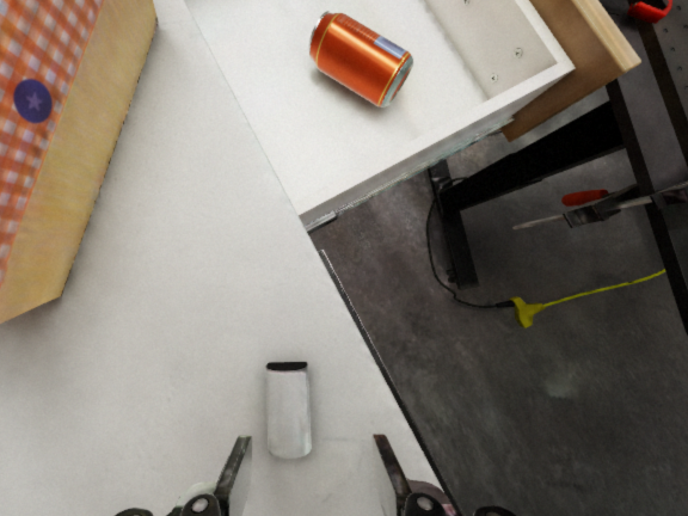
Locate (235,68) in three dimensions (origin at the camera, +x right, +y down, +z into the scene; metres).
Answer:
(-0.155, -0.268, 0.340)

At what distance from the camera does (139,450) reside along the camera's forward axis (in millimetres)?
177

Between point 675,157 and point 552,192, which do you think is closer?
point 675,157

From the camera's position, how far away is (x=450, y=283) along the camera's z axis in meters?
1.119

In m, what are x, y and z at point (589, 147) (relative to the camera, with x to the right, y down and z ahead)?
(0.405, -0.196, 0.511)

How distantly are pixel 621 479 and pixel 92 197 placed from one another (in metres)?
1.717

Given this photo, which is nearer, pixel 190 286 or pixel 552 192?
pixel 190 286

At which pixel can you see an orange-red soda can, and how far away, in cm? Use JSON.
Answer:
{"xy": [332, 56], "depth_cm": 30.6}

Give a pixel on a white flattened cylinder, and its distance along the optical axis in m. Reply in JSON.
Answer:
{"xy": [283, 385], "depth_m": 0.174}

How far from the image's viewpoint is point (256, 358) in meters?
0.187

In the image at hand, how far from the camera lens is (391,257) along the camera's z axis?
3.581ft

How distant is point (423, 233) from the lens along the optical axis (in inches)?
43.64

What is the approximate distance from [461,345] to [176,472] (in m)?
1.091

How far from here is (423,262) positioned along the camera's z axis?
110.7cm

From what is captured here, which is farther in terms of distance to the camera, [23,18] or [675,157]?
[675,157]

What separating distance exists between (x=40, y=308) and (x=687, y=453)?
1859mm

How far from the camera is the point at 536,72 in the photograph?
0.315m

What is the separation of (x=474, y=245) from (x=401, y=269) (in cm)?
29.8

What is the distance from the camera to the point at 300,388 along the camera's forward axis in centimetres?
17.7
